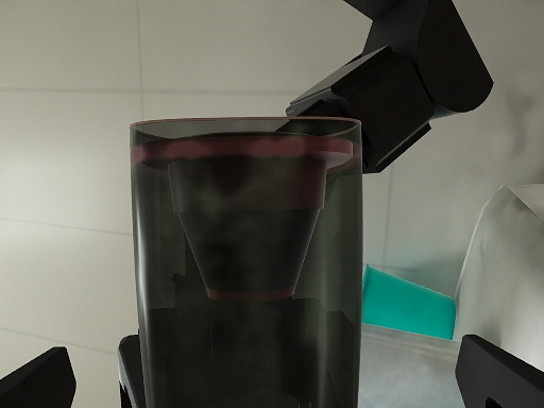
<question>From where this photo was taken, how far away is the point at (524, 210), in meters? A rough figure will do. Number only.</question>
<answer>0.52</answer>
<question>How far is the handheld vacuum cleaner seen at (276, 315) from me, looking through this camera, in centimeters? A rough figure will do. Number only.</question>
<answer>13</answer>
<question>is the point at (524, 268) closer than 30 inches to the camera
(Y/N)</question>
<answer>Y.</answer>
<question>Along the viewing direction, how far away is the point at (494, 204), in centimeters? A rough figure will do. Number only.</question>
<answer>62</answer>
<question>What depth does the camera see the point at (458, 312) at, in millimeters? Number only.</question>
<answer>646</answer>
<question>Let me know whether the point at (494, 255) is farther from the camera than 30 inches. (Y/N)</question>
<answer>N.</answer>
